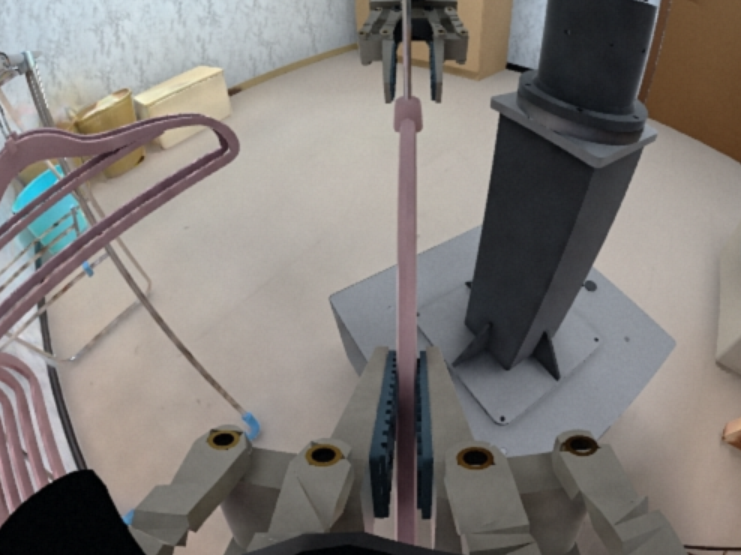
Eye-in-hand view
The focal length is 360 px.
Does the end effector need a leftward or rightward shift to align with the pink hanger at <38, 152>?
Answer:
Hmm, left.
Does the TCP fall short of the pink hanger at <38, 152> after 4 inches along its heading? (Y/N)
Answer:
N.
